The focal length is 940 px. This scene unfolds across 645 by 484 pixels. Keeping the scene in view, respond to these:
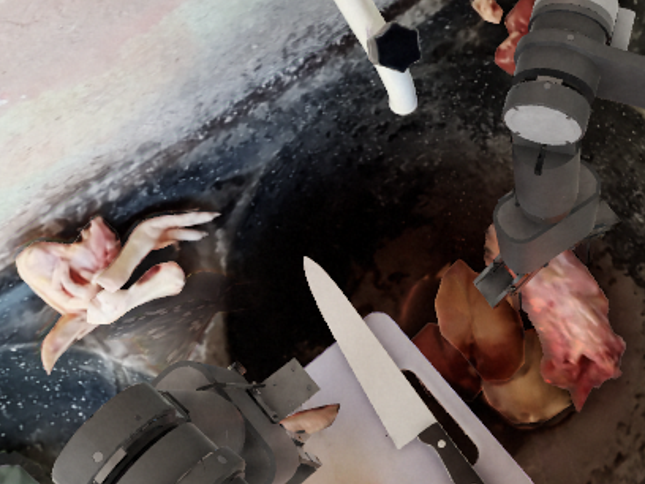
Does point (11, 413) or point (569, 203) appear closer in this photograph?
point (569, 203)

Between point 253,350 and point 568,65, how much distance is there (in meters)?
0.389

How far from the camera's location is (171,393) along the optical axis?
44.5cm

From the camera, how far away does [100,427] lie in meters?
0.375

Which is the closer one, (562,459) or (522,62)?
(522,62)

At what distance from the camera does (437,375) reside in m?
0.794

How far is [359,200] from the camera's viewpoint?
3.136 ft

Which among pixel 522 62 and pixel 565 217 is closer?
pixel 522 62

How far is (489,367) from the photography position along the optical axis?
933 mm

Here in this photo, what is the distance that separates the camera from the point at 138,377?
835mm

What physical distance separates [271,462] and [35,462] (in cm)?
47.6

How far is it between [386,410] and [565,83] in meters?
0.314

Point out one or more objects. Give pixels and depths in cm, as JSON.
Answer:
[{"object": "pink raw meat", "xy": [582, 359], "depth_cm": 88.9}, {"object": "knife", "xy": [359, 342], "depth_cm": 80.1}]

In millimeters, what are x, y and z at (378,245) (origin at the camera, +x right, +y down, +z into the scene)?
(59, 4, 988)

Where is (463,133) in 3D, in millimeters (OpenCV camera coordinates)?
(141, -108, 939)

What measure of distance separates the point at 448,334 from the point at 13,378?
424mm

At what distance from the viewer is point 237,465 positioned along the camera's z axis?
0.385m

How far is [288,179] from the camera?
0.884 metres
